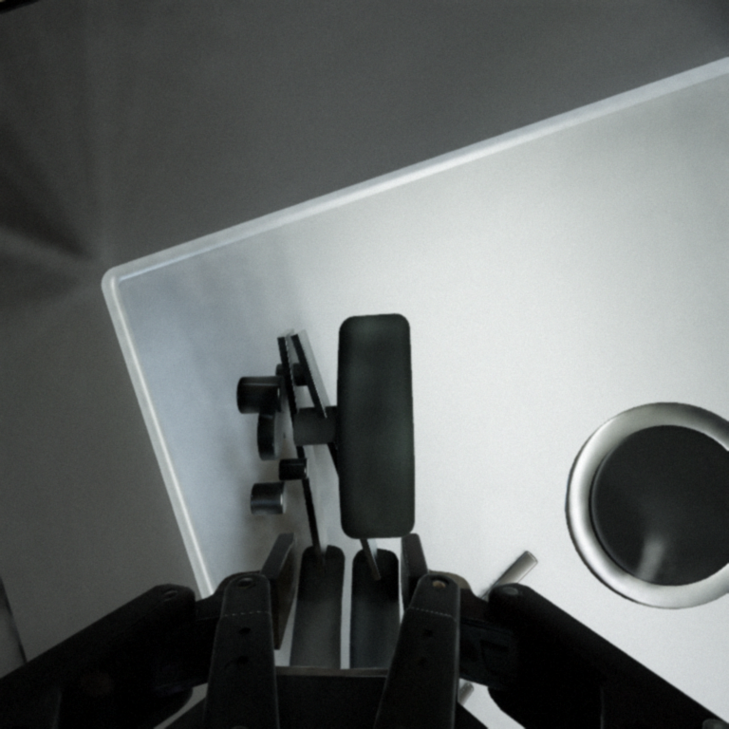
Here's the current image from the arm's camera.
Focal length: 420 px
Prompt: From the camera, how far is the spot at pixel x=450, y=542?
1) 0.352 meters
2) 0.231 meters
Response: 2

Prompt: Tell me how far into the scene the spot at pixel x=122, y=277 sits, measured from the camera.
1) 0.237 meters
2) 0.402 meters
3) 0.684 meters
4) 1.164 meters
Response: 1

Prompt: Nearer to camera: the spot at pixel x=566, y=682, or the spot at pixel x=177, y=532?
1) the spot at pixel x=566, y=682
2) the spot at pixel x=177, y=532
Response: 1

